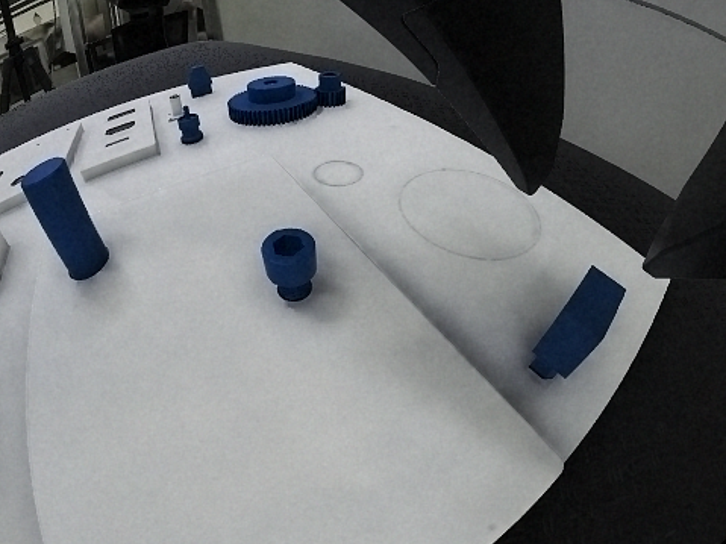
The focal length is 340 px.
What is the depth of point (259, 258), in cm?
9.5
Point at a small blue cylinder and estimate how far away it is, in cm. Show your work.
Location: (293, 265)
Opposite edges: (264, 265), (316, 265)
Size in the image = 316 - 264 = 52 px
Real size ≈ 1.2 cm
Distance from the camera = focal length * real size / size in the image = 340 * 1.2 / 52 = 7.8 cm
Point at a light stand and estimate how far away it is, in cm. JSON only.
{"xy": [12, 46], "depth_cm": 42.5}
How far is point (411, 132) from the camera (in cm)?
19.4
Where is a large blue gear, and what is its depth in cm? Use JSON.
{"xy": [285, 91], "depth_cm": 20.7}
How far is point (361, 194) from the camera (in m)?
0.14
